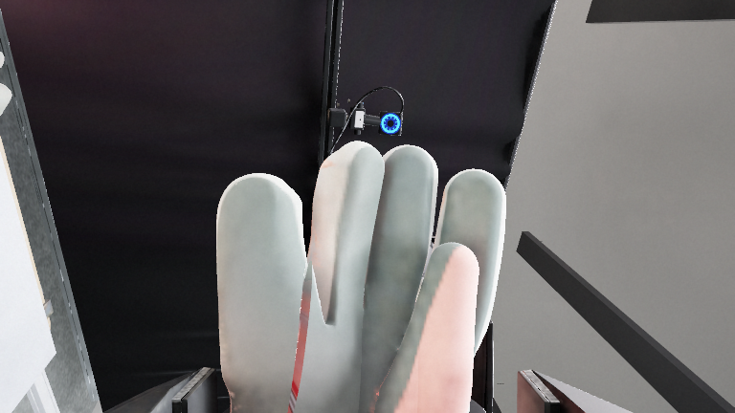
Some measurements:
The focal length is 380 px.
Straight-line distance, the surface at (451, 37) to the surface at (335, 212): 117.5 cm.
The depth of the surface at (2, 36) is 118.3 cm.
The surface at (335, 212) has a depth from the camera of 14.0 cm.
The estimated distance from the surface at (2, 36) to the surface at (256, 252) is 161.8 cm.
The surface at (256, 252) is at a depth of 12.9 cm.
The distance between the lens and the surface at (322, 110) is 109.9 cm.
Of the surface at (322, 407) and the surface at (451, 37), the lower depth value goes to the surface at (322, 407).
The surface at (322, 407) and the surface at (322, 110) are 103.5 cm apart.
